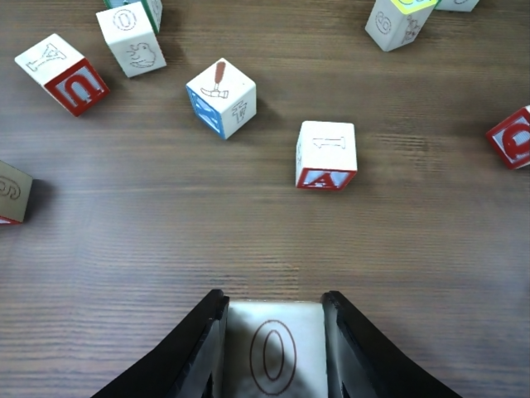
### Distance of the cube at column 65, row 62 from the gripper fingertips?
[A] 0.27 meters [B] 0.18 meters
B

